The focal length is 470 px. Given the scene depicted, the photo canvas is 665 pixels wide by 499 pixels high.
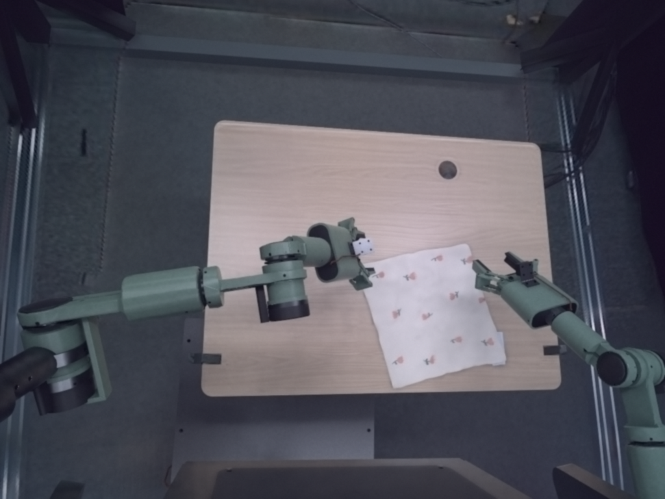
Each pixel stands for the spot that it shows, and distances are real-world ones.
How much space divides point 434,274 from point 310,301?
0.29m

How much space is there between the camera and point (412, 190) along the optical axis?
109.7 centimetres

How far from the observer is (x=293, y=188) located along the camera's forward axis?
104.9 cm

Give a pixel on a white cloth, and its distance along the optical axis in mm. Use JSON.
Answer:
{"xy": [413, 315], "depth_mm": 1035}

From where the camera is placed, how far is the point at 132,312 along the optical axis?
1.921 feet

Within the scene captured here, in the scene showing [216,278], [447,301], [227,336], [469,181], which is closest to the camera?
[216,278]

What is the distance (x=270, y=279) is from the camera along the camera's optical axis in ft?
2.00

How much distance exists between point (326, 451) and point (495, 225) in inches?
29.11

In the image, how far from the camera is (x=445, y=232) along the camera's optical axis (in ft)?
3.58

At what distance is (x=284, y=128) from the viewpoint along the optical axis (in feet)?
3.52

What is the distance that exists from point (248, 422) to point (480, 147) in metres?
0.93

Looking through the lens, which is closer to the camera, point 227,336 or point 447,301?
point 227,336

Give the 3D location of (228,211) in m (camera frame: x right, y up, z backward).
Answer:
(-0.226, 0.083, -1.015)

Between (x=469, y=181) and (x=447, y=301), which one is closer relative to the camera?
(x=447, y=301)

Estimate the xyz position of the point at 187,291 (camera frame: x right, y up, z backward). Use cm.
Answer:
(-18.4, -5.3, -59.1)

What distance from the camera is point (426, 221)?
1.09 m

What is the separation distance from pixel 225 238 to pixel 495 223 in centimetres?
63.2

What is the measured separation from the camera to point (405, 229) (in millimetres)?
1075
